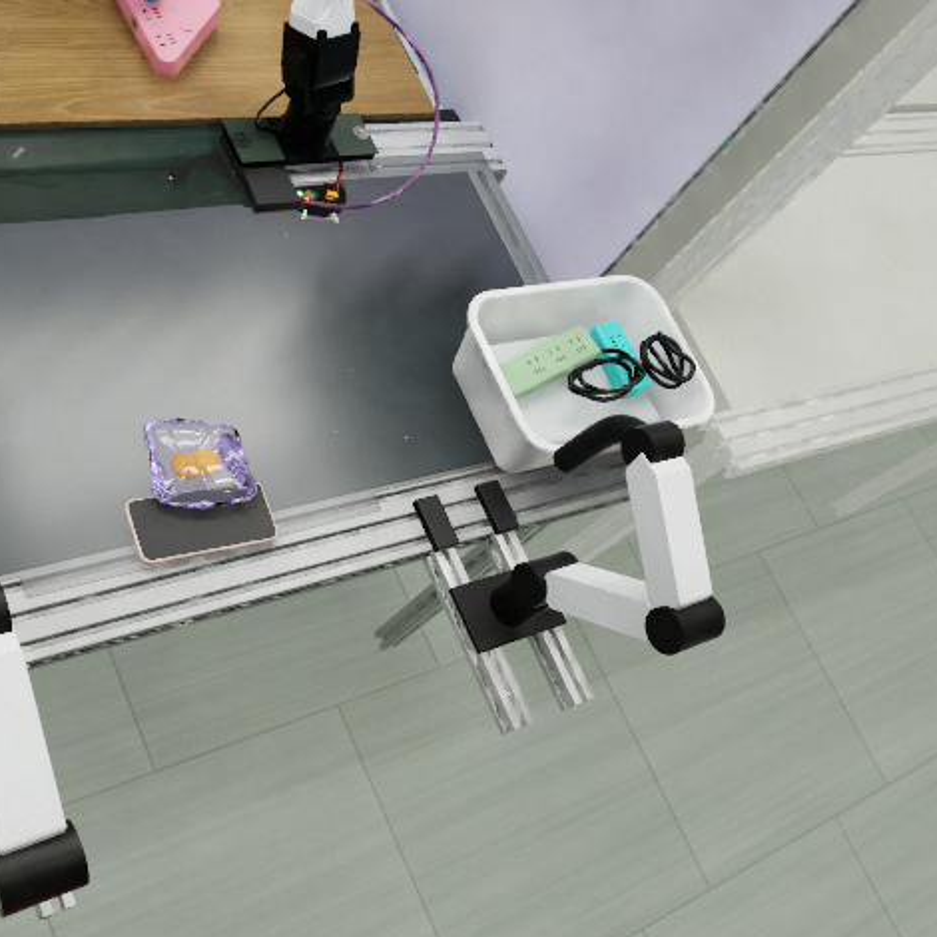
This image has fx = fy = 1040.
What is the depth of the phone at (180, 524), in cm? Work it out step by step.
Actual size ≈ 15.1 cm
Edge pixels: (132, 534), (269, 508)
Size in the image = √((269 - 132)² + (534 - 508)²) = 139 px
Depth = focal length · actual size / size in the image = 1040 · 15.1 / 139 = 113.0 cm
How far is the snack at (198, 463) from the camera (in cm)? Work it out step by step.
Actual size ≈ 10.0 cm
Edge pixels: (151, 463), (246, 463)
Size in the image = 246 - 151 = 95 px
Depth = focal length · actual size / size in the image = 1040 · 10.0 / 95 = 109.5 cm
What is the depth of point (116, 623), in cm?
101.7
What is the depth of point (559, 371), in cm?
126.4
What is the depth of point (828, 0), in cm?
105.3
